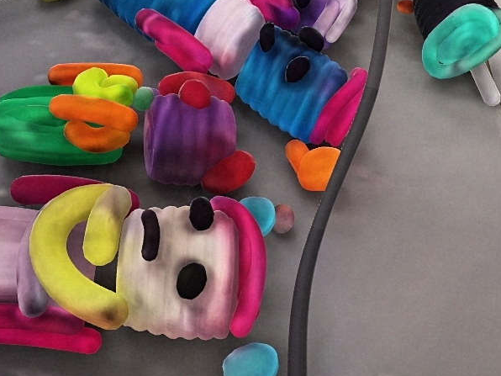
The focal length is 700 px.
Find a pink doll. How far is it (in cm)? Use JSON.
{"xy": [177, 259], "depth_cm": 17.2}
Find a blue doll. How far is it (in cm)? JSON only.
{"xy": [309, 82], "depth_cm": 24.0}
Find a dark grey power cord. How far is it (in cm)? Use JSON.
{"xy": [373, 80], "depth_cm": 16.9}
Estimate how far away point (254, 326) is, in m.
0.20
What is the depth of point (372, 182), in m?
0.25
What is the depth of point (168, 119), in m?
0.22
